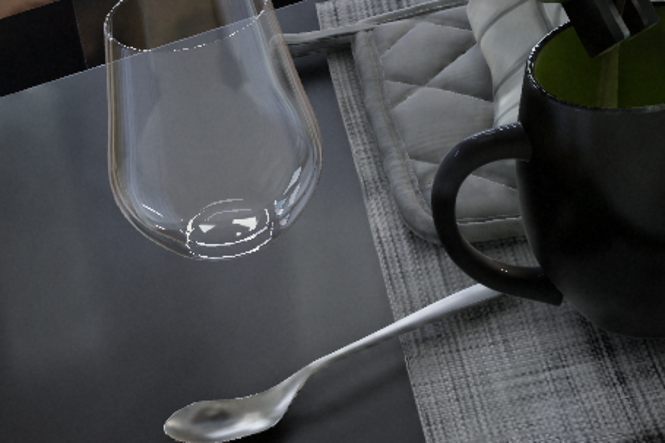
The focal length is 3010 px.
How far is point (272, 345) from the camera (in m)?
1.217
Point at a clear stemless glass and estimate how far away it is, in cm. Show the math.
Pixel: (222, 151)
Opposite edges: (108, 132), (318, 127)
Size in the image = √((318 − 108)² + (132 − 127)²) = 210 px
Actual size ≈ 8.8 cm
Distance = focal length × actual size / size in the image = 3010 × 8.8 / 210 = 126.1 cm
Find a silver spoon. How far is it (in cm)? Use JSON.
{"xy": [198, 421], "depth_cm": 116.9}
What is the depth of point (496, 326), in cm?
119.8
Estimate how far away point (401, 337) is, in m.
1.204
